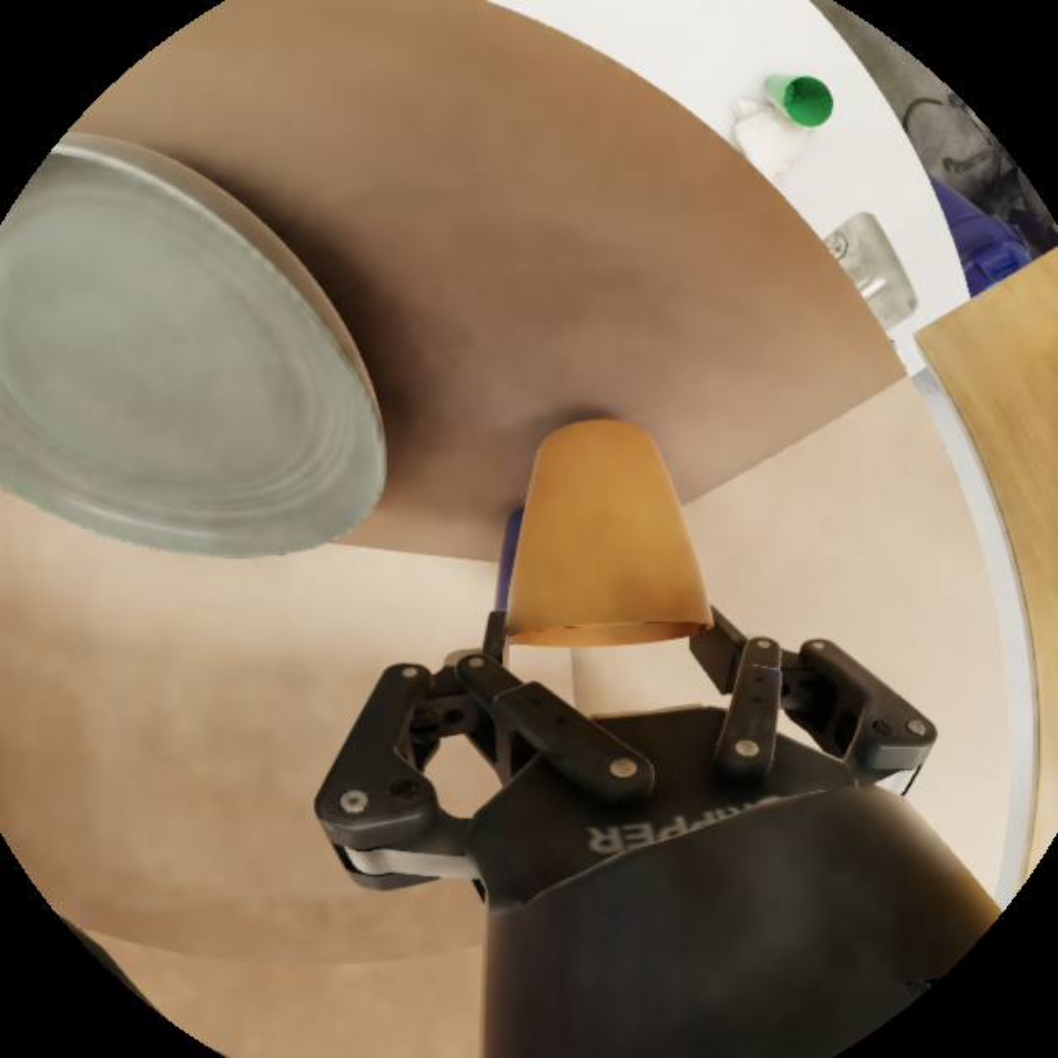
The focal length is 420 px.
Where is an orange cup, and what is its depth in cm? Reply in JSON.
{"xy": [609, 529], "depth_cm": 12.7}
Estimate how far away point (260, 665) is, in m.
0.242
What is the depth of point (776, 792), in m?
0.060
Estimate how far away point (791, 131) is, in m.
0.300
